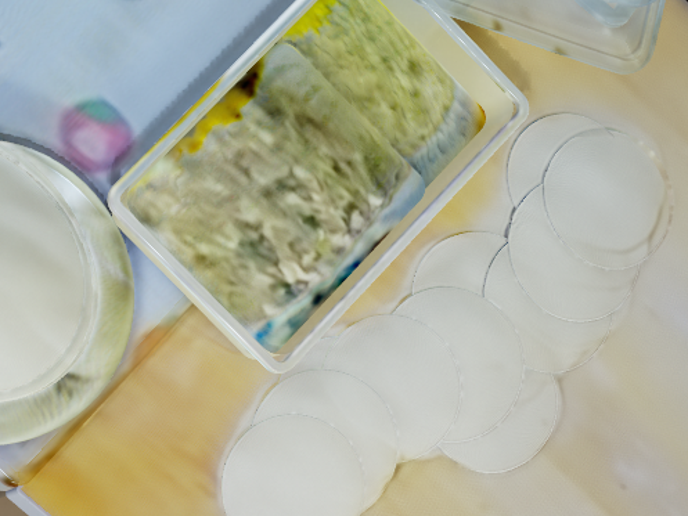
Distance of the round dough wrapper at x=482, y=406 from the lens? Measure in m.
2.45 meters.

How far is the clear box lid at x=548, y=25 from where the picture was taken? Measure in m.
2.42 meters.

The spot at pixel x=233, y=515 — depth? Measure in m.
2.38 meters.

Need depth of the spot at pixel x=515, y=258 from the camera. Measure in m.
2.48 meters.

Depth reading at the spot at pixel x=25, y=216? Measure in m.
2.32 meters.

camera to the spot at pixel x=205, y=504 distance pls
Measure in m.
2.37 meters.

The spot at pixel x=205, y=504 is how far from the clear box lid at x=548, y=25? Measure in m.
0.44 meters.

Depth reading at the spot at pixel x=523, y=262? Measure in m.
2.48 meters.

